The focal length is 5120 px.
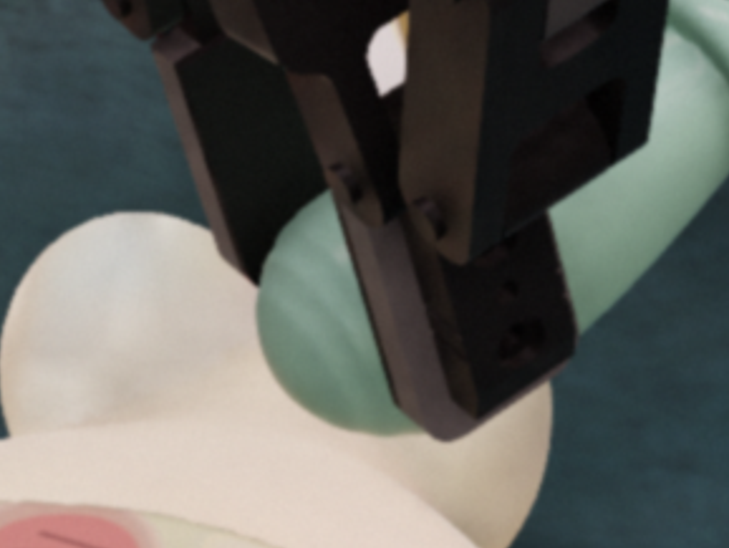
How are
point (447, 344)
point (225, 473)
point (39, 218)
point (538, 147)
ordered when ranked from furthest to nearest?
point (39, 218)
point (225, 473)
point (447, 344)
point (538, 147)

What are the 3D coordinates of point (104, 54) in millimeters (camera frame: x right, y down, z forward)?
(-45, -38, 892)

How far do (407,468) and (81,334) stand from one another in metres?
0.052

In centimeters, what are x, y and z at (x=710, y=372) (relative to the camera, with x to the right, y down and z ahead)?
(5.5, 1.6, 81.3)

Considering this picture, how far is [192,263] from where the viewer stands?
74.6 cm

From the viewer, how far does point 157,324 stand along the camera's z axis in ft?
2.439

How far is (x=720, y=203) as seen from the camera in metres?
0.850

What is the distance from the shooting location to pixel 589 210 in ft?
1.939

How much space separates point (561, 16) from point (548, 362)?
0.083m

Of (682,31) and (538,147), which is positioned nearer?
(538,147)

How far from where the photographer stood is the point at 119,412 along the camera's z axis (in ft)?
2.443

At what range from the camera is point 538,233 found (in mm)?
563

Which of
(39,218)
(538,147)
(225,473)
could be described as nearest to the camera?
(538,147)

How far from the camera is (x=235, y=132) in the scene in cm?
59.1

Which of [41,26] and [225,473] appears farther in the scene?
[41,26]

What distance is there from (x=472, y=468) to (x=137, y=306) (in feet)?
0.178

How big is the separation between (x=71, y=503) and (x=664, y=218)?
14.1 cm

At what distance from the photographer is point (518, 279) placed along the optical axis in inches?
22.24

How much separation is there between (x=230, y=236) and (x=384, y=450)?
139 mm

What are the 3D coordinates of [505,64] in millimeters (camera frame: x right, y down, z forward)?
(14, -20, 500)

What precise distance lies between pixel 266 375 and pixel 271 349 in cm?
15.4

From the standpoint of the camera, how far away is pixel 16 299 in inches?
29.65
